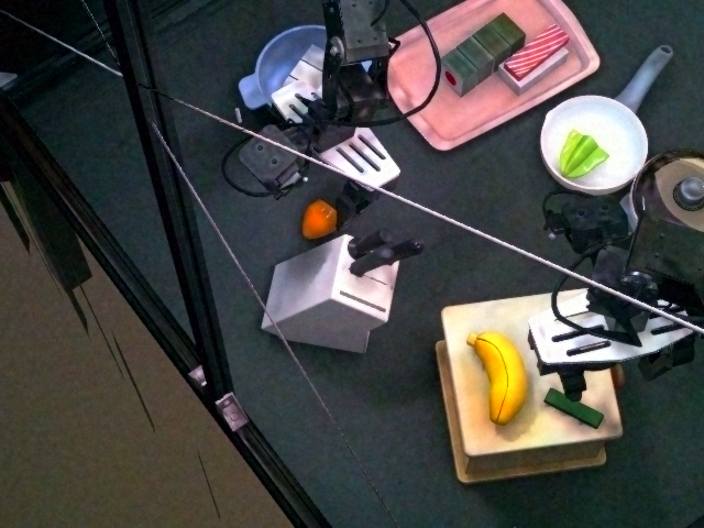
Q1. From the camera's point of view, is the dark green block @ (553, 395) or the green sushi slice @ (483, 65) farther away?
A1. the green sushi slice

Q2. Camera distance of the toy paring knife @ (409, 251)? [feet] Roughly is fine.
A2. 5 ft

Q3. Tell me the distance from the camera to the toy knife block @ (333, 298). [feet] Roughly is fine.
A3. 5 ft

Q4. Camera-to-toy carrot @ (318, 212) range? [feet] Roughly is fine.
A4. 5 ft

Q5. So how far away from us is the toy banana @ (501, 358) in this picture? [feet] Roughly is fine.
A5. 5 ft

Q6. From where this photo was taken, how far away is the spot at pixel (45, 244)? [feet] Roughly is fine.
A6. 6 ft

